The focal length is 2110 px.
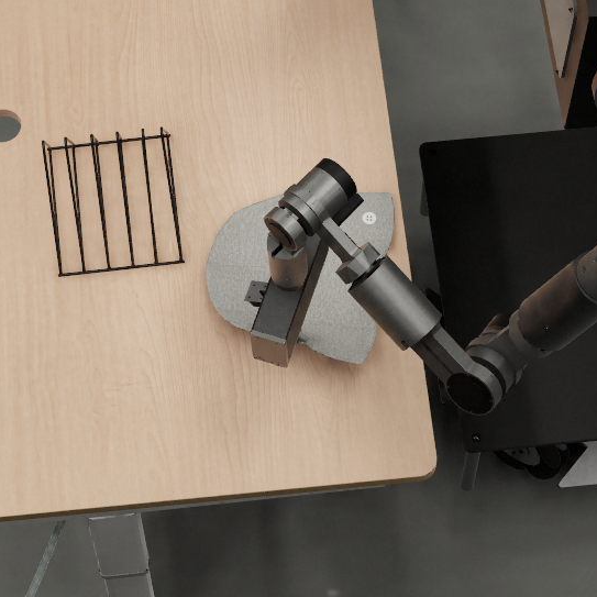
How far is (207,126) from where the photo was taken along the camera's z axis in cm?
279.8

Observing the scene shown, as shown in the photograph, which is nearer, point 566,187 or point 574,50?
point 574,50

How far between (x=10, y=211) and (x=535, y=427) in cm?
79.6

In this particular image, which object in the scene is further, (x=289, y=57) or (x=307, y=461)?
(x=289, y=57)

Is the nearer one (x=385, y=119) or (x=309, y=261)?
(x=309, y=261)

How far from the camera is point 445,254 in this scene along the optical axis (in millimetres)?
3075

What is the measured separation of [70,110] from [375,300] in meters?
0.684

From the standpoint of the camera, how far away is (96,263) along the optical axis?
270.9 cm

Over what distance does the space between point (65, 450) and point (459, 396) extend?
0.533 metres

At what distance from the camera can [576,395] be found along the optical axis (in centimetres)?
297.7

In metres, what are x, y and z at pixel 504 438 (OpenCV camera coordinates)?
(0.288, 0.195, 2.949)

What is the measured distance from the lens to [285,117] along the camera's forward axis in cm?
280.5

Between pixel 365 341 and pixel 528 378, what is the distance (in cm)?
43.7

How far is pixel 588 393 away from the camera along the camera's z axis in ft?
9.774

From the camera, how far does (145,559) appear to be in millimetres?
2774

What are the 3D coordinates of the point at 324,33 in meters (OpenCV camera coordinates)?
(0.036, -0.360, 2.863)

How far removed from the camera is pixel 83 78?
2831mm
